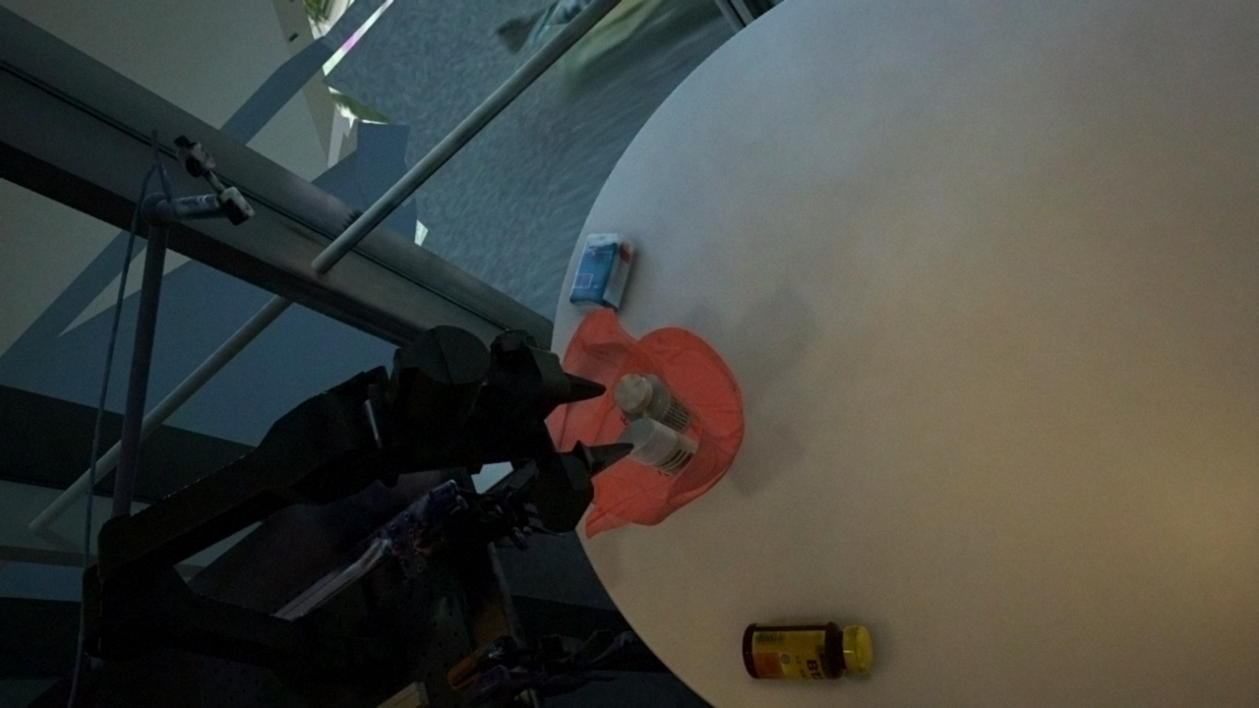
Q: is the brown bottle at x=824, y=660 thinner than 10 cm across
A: yep
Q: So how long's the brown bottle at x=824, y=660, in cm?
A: around 9.0 cm
